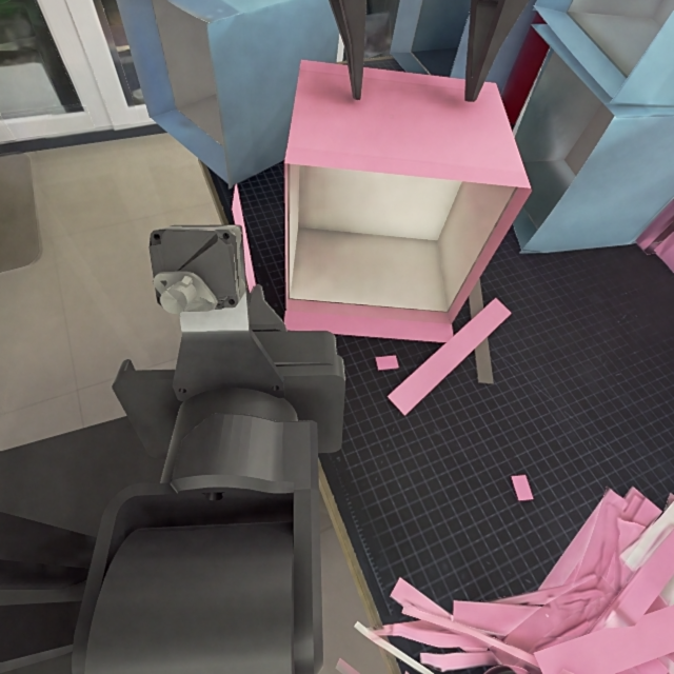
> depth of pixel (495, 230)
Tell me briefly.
Pixel (495, 230) sits 30.5 centimetres from the camera.
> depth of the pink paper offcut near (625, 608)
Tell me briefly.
The pink paper offcut near (625, 608) sits 26.8 centimetres from the camera.
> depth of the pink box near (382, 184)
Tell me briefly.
The pink box near (382, 184) sits 38.7 centimetres from the camera.
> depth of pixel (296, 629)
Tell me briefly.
Pixel (296, 629) sits 12.8 centimetres from the camera.
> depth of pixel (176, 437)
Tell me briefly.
Pixel (176, 437) sits 17.4 centimetres from the camera.
